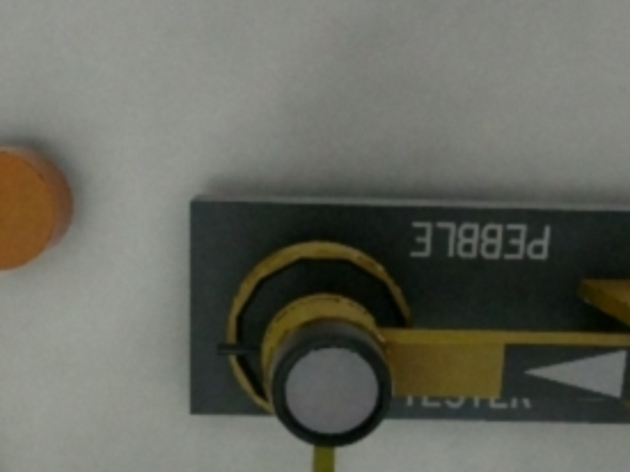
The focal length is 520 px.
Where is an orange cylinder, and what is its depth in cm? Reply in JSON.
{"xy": [1, 211], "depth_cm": 15.1}
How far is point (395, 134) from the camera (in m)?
0.16
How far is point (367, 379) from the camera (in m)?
0.11
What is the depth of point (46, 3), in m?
0.16
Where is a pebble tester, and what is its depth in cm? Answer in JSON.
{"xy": [564, 289], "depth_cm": 15.6}
